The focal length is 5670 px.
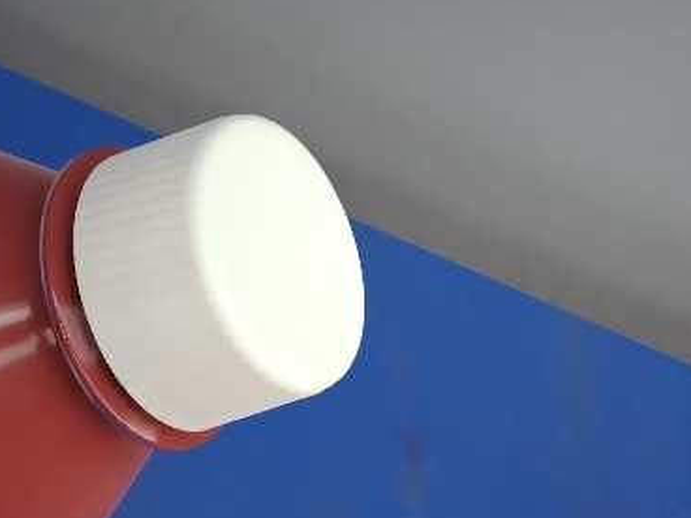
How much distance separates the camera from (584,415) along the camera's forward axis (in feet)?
3.470

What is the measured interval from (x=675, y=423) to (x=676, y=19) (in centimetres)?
8.6

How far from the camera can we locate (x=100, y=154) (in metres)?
0.597

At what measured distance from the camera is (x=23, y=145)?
0.929m

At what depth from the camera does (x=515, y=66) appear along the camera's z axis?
3.471 ft

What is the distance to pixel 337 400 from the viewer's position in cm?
98.7

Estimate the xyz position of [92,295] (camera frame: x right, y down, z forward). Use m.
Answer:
(-0.026, 0.004, 0.583)

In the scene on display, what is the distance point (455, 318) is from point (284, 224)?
17.33 inches

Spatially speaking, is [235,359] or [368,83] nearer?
[235,359]

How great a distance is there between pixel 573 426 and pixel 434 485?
0.055 m

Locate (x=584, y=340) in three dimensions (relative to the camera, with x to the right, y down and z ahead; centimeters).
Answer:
(4.5, 1.5, 106.6)

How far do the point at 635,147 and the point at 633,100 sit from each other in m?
0.024

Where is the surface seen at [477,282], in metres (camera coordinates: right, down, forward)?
(0.024, 0.004, 1.039)

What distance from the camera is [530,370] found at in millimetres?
1046

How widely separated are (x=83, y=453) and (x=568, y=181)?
0.527 m

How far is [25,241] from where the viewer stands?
0.591 metres

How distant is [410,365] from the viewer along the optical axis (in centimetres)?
101.1

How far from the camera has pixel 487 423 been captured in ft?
3.371
